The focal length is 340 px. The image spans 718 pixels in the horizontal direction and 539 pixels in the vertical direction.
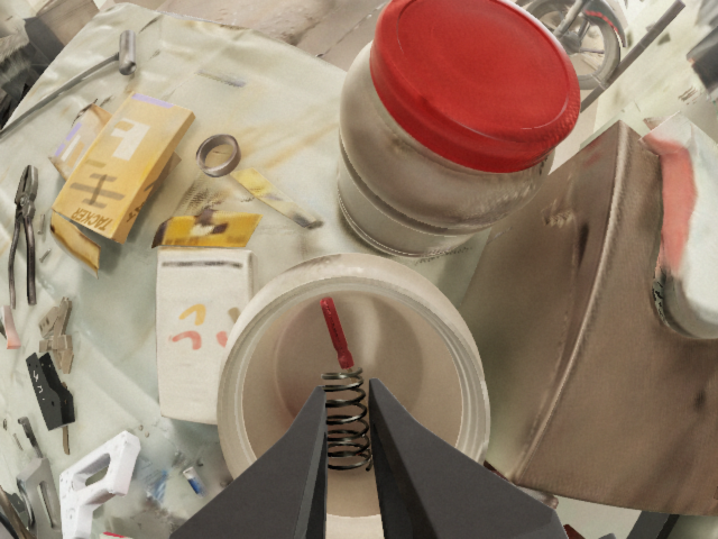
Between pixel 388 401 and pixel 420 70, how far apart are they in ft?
0.454

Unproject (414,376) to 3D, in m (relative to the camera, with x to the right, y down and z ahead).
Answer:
(0.053, 0.102, 0.312)

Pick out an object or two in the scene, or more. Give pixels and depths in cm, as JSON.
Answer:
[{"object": "yellow box", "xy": [131, 148], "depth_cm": 29.5}, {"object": "white stapler", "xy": [74, 527], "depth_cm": 20.0}, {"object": "dark handled pliers", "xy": [27, 199], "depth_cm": 30.9}, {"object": "small spring", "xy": [350, 454], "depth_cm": 9.5}, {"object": "white box", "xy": [213, 285], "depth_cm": 29.6}]

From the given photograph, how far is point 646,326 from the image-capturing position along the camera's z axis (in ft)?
0.432

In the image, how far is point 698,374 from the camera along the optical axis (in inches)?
5.06

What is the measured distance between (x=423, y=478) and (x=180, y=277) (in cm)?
30.7

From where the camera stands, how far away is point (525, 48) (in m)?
0.146

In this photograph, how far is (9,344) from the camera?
26.7 centimetres

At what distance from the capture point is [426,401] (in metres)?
0.274

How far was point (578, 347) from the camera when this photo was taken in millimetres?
128

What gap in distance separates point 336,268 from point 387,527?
0.379 feet

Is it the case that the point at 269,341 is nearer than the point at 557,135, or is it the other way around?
the point at 557,135

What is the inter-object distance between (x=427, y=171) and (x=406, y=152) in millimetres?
15

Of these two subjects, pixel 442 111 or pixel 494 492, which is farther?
pixel 442 111

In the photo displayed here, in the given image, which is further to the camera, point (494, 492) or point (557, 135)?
point (557, 135)

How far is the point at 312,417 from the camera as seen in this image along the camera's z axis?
0.082m

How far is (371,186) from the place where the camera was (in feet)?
0.671

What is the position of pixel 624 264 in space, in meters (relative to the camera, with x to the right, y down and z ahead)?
(0.135, -0.003, 0.136)
